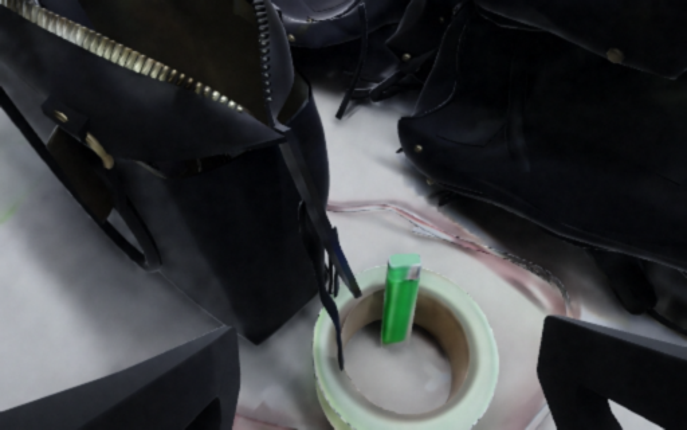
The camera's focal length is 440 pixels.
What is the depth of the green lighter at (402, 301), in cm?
28.9
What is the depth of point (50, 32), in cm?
17.5
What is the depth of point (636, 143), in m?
0.279
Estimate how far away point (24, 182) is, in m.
0.405
